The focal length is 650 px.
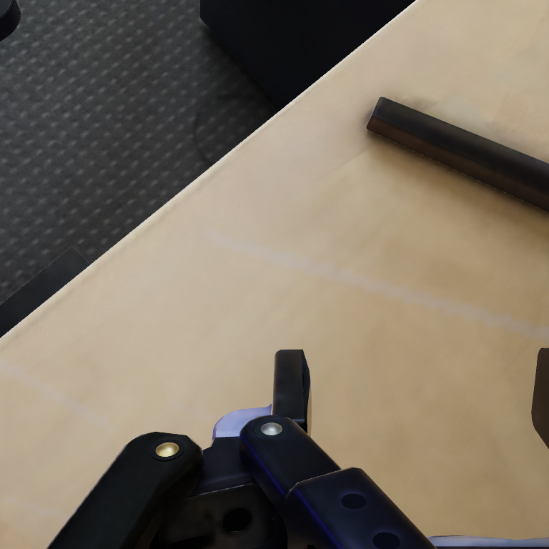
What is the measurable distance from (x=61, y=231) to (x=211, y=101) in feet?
1.194

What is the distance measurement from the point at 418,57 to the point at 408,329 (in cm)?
15.3

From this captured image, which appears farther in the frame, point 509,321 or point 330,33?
point 330,33

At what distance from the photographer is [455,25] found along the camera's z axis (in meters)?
0.362

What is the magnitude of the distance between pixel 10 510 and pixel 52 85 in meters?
1.056

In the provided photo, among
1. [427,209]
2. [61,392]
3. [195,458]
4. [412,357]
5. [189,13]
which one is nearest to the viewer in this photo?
[195,458]

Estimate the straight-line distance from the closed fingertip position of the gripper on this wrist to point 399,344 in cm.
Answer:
13.6

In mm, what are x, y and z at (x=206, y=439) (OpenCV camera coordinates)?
(-29, 71, 279)

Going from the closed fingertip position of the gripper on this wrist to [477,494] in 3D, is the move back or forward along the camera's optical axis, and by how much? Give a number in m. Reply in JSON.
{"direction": "forward", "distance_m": 0.117}

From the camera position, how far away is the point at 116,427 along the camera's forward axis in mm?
277

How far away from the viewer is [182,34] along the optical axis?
4.065 ft

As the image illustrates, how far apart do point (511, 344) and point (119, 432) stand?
185 millimetres

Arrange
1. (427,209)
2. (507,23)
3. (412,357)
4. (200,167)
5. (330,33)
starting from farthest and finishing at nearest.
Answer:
1. (200,167)
2. (330,33)
3. (507,23)
4. (427,209)
5. (412,357)

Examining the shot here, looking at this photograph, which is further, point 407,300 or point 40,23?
point 40,23

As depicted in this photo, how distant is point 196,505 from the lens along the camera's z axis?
110mm

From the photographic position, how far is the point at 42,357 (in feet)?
0.926

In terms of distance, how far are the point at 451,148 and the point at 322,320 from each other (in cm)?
10.8

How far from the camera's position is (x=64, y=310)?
0.950 ft

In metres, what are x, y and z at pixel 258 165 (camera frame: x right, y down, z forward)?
(-0.008, -0.054, 0.322)

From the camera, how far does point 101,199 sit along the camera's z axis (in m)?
1.118

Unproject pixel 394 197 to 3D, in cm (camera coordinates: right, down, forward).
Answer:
(6.0, -3.9, 32.5)

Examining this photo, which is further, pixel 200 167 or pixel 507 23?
pixel 200 167

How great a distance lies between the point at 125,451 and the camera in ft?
0.364

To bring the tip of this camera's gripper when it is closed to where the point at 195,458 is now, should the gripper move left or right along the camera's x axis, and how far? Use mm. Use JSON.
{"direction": "left", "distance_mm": 50}

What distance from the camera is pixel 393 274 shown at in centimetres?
31.2

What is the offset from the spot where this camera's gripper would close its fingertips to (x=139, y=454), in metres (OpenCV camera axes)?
(-0.059, 0.005, -0.057)

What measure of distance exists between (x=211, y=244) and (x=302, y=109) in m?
0.089
